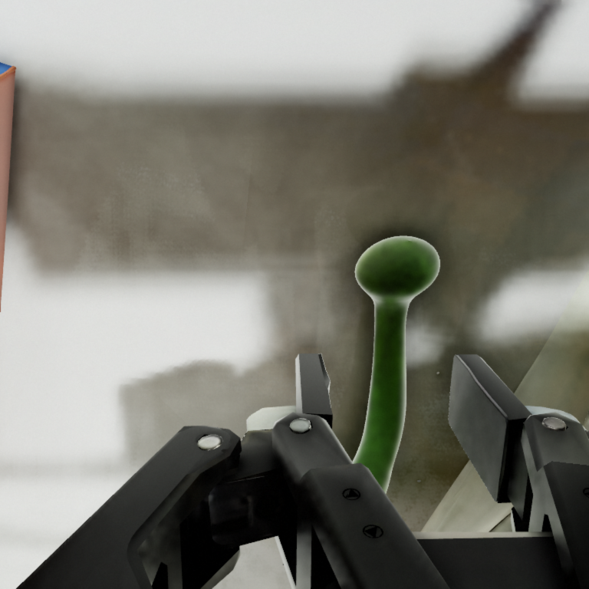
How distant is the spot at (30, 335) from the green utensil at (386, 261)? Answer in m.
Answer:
approx. 0.103 meters
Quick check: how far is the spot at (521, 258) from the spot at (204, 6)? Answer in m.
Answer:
approx. 0.099 meters
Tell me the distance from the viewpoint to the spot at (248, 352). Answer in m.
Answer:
approx. 0.178 meters
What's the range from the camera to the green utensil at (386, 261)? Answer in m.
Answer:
approx. 0.139 meters
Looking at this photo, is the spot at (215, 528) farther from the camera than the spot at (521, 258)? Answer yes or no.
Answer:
no
